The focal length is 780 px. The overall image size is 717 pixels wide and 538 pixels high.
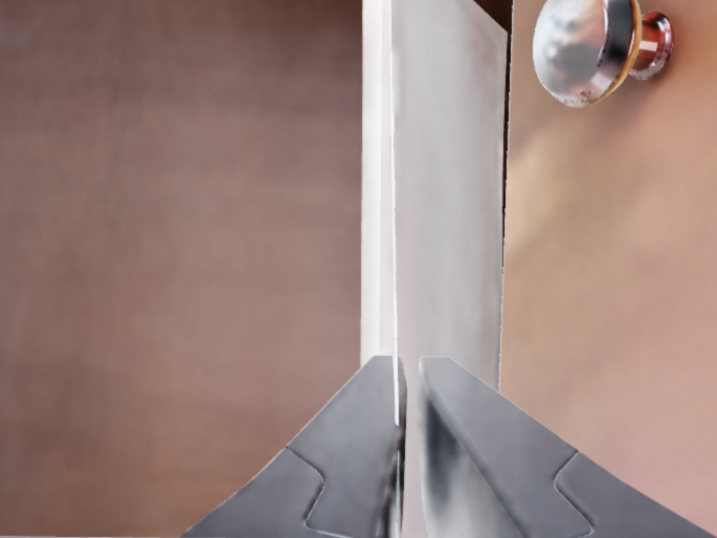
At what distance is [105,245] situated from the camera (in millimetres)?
262

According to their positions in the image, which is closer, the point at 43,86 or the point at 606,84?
the point at 606,84

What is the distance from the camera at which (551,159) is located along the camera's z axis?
0.644 feet

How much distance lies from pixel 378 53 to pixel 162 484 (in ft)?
0.557

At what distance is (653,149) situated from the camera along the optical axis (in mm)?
167

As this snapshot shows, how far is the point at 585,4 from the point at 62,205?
0.177 metres

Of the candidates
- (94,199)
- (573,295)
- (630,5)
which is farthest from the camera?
(94,199)

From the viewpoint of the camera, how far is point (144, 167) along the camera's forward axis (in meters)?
0.266

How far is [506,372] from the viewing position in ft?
0.708

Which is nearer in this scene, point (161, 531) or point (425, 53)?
point (425, 53)

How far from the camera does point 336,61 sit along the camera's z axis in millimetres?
292

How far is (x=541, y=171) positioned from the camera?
0.200 meters

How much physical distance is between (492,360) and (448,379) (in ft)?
0.717

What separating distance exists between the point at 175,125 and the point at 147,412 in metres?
0.101

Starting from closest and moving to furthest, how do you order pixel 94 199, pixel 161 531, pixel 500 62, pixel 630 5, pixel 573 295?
pixel 630 5 → pixel 573 295 → pixel 94 199 → pixel 161 531 → pixel 500 62

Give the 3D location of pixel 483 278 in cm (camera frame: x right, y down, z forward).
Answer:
(4.7, 0.4, 29.5)

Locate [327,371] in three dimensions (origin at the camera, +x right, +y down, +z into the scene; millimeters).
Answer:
(-12, 40, 302)

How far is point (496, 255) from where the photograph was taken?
12.26 inches

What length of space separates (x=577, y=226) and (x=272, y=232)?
130 mm

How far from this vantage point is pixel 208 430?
284mm

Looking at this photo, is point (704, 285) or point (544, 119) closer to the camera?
point (704, 285)

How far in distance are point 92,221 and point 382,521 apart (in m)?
0.217

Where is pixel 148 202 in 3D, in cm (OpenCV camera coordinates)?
(-7.2, -2.3, 26.7)
